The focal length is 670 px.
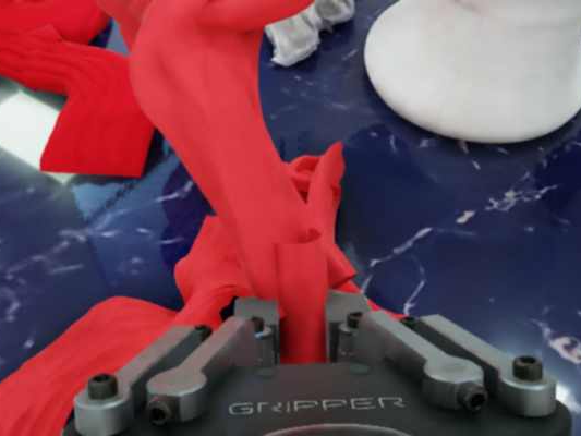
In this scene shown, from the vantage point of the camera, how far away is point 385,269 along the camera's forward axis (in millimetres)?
385

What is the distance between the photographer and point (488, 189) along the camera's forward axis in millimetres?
424

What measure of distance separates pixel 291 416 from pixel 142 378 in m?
0.030

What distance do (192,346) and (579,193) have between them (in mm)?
342

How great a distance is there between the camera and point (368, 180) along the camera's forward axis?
430 millimetres

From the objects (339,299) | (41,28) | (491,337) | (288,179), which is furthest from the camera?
(41,28)

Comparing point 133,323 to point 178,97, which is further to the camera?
point 133,323

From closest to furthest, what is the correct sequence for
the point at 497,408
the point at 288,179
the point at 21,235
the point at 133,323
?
1. the point at 497,408
2. the point at 288,179
3. the point at 133,323
4. the point at 21,235

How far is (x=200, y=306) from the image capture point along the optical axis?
322mm

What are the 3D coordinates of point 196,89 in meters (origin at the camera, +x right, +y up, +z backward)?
(-0.030, 0.040, -0.211)

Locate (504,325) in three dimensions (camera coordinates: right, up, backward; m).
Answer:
(0.115, -0.058, -0.360)

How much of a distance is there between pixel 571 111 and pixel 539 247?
114 mm

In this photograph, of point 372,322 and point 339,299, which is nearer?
point 372,322

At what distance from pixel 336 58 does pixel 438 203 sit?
159 millimetres

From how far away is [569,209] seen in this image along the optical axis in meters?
0.412

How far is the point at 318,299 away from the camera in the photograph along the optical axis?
0.194 meters

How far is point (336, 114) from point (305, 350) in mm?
300

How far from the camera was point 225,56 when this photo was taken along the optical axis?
0.734 ft

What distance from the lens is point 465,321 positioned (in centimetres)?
36.2

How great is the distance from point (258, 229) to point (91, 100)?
283mm

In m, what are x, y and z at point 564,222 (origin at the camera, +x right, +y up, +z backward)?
(0.167, -0.003, -0.406)

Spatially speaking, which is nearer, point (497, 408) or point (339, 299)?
point (497, 408)

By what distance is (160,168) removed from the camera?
17.27 inches
